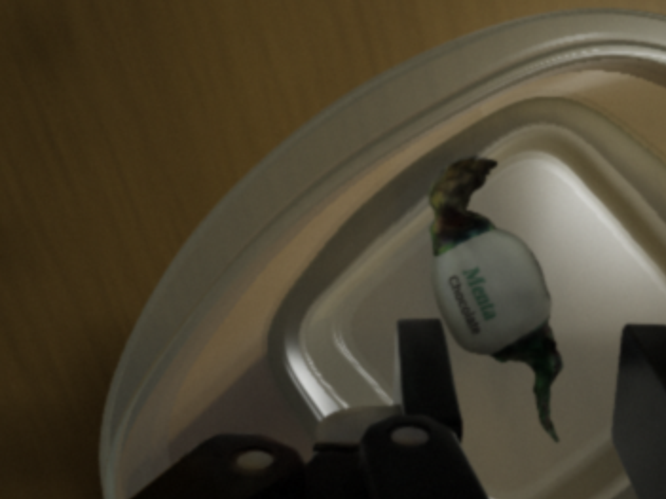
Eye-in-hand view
> What's the distance to the spot at x=124, y=332 from the camera position? Answer in millimetres. Answer in JSON.
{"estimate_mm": 216}
> Estimate the distance from the camera to the candy @ x=492, y=310. Answer in millimetres. Answer in JSON.
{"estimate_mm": 190}
> Is the spot at x=469, y=260 set back farther from the camera than the spot at x=4, y=452? Answer in JSON.
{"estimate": false}
> If I'm looking through this camera, how far away is the spot at x=37, y=399? Answer in millimetres. Answer in JSON.
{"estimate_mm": 221}
> depth from camera for the spot at x=539, y=403
Answer in millimetres. Answer in JSON.
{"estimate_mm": 200}
